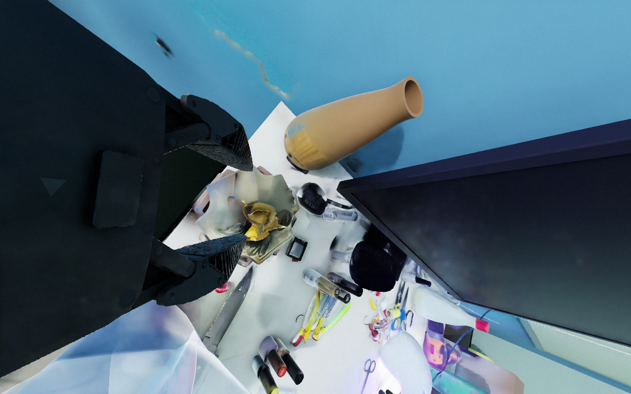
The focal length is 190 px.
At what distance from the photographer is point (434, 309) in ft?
1.868

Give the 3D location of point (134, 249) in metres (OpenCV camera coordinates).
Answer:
(-0.059, 0.017, 0.063)

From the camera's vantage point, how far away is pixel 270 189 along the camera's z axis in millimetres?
277

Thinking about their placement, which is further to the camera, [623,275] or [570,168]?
[623,275]

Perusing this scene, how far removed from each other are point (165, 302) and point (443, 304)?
0.698m

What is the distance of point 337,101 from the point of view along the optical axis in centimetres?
27.2

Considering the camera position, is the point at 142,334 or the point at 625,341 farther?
the point at 625,341

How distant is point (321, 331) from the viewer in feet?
1.342

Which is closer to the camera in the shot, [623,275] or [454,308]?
[623,275]

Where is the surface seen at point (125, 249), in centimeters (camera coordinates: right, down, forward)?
(-5.9, 1.6, 6.0)

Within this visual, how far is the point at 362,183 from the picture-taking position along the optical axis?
29.3 centimetres

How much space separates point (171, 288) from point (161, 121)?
3.06 inches

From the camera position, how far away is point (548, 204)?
0.192 metres

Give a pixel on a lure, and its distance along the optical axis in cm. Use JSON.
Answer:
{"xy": [332, 321], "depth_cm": 42.8}

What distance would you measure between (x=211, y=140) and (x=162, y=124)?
48mm

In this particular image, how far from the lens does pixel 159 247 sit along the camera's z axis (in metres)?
0.086

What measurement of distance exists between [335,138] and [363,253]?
0.617ft

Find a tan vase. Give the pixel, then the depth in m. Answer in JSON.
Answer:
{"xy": [342, 121], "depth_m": 0.256}

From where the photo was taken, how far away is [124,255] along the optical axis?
0.060 metres
